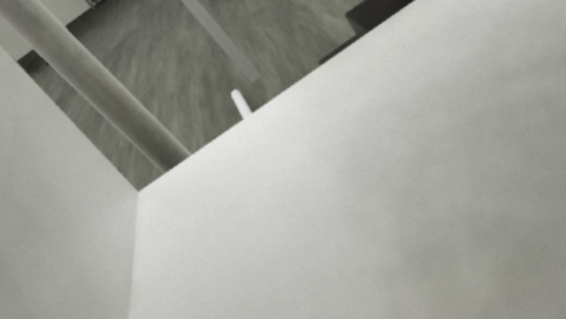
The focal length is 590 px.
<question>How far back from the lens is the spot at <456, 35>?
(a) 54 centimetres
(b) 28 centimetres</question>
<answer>(b)</answer>
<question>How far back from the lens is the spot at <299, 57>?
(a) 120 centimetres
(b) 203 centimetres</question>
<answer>(b)</answer>
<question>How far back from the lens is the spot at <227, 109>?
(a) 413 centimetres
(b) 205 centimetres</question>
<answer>(b)</answer>
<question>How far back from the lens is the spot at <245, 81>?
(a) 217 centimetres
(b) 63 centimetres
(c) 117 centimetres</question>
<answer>(a)</answer>
